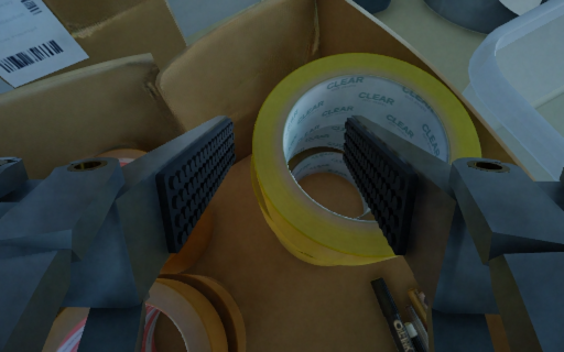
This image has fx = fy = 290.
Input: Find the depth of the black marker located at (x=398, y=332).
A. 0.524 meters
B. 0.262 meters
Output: B. 0.262 meters
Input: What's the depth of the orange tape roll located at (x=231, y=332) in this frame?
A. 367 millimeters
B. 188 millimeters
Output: B. 188 millimeters
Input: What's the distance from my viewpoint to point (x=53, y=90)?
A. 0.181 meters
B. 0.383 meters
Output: A. 0.181 meters
